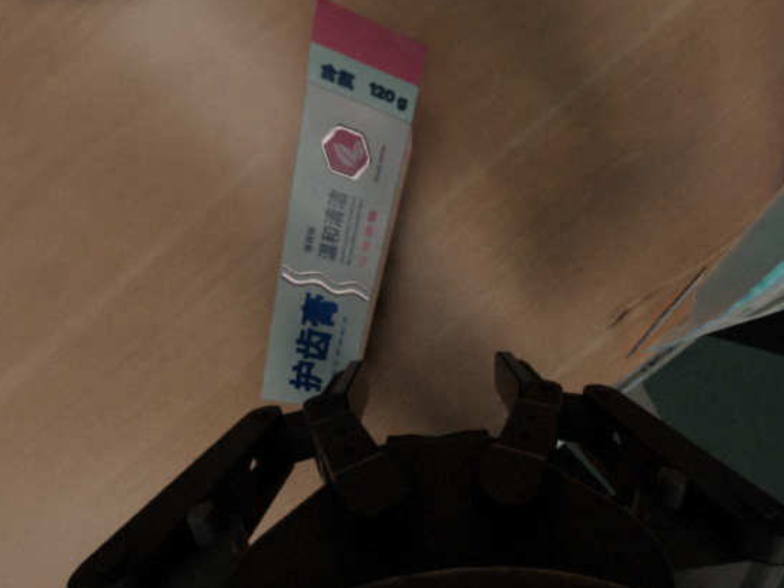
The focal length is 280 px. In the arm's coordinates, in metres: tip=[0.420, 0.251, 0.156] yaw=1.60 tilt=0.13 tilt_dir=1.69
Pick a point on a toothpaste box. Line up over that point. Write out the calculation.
Toothpaste box: pixel (354, 224)
Where the gripper would land: (414, 328)
Offset right in the picture ≈ -0.035 m
Offset up in the picture ≈ 0.079 m
Picture right, in the arm's axes = (cos(yaw), sin(yaw)) = (cos(1.60), sin(1.60)) = (-0.029, 1.000)
Picture up, in the arm's axes = (-sin(yaw), cos(yaw)) = (-1.000, -0.029)
Move = offset right · picture right + offset up · picture up = -0.035 · (-0.029, 1.000) + 0.079 · (-1.000, -0.029) = (-0.078, -0.037) m
New position = tip + move = (0.420, 0.251) + (-0.078, -0.037) = (0.342, 0.214) m
Distance to move = √((-0.078)² + (-0.037)²) = 0.086 m
Lined up before the move (within 0.02 m)? 0.086 ≥ 0.02, so no
